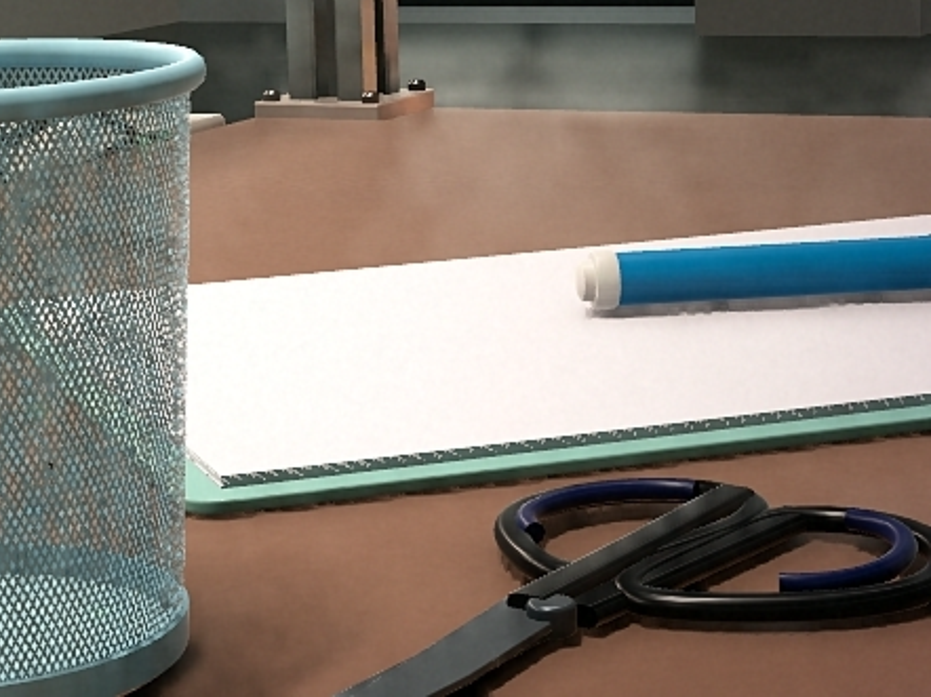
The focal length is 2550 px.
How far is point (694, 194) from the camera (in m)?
0.898
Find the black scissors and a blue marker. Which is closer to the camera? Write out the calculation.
Black scissors: at (601, 575), depth: about 44.4 cm
Blue marker: at (679, 270), depth: about 66.2 cm
Comparison: 44.4 < 66.2
Closer: black scissors
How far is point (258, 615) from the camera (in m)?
0.451
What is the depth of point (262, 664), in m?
0.425
